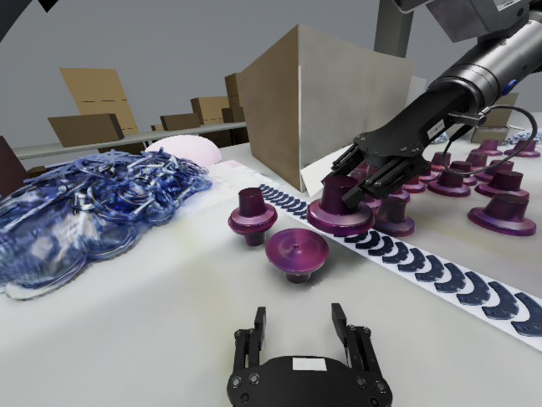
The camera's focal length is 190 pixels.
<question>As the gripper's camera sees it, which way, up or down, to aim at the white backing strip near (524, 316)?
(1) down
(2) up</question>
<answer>(1)</answer>
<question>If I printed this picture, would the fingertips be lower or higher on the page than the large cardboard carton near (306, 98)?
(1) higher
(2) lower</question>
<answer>(2)</answer>
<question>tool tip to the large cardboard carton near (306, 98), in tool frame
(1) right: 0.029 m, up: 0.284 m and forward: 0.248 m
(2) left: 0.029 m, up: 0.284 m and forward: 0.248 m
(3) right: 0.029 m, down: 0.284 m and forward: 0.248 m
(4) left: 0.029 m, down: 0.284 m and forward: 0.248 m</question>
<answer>(1)</answer>
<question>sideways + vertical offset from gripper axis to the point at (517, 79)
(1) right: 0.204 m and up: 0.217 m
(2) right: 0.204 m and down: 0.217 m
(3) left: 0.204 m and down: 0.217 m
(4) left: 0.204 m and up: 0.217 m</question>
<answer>(1)</answer>
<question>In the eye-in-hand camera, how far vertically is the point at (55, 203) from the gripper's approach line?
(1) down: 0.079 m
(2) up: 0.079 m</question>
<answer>(2)</answer>
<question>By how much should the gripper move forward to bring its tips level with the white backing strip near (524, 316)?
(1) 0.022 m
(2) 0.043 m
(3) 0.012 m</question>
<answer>(1)</answer>
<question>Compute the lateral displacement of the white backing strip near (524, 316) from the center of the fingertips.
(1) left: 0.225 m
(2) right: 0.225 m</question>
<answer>(2)</answer>
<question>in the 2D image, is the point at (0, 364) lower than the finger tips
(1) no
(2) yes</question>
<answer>(2)</answer>
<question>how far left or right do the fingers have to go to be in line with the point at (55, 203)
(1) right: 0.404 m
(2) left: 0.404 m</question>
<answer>(2)</answer>
